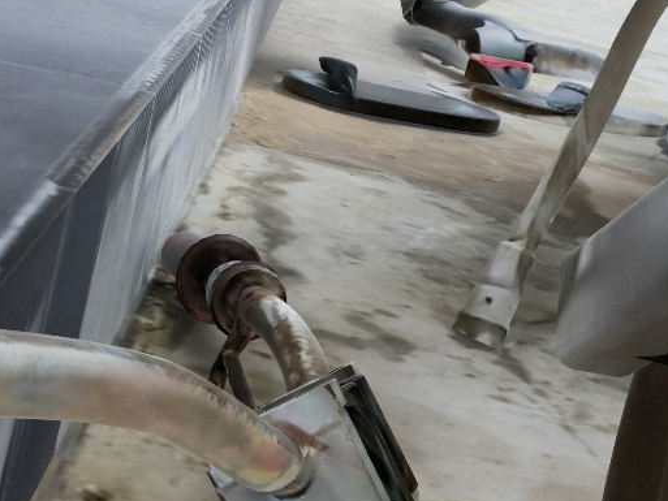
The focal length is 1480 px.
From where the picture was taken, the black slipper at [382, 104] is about 1687 mm away.
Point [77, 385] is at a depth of 387 mm.
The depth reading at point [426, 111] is 1707 mm.
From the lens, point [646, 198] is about 361 mm away.
